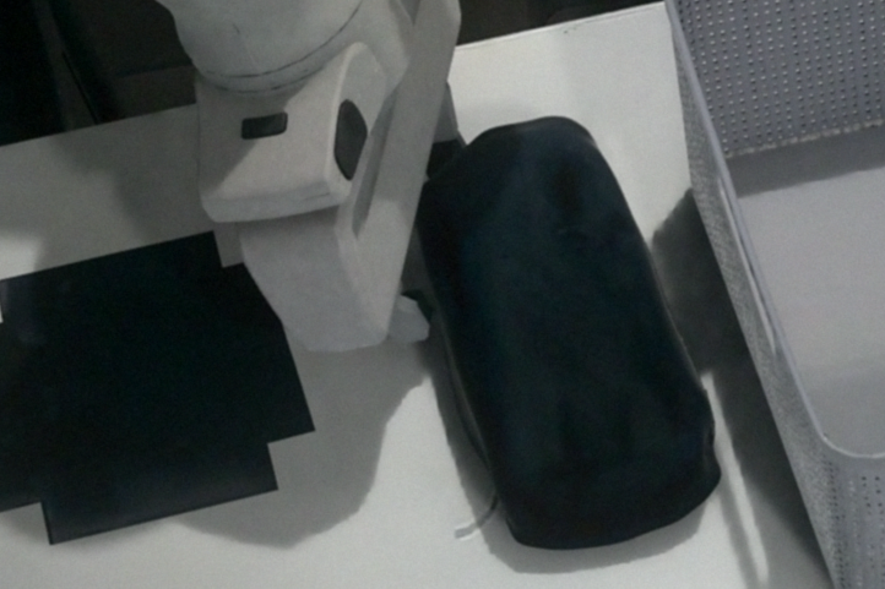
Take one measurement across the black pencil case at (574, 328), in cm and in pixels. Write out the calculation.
Actual size ≈ 10.0 cm
Edge pixels: (450, 379), (664, 292)
Apparent size = √((664 - 450)² + (379 - 292)²) = 231 px
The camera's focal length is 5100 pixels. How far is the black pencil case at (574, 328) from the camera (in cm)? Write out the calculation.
Distance = focal length · actual size / apparent size = 5100 · 10.0 / 231 = 220.8 cm
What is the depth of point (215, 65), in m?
2.12
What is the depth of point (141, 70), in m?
2.63
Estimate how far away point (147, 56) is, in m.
2.63
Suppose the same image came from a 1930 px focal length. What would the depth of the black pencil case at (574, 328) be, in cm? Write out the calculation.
Distance = focal length · actual size / apparent size = 1930 · 10.0 / 231 = 83.5 cm
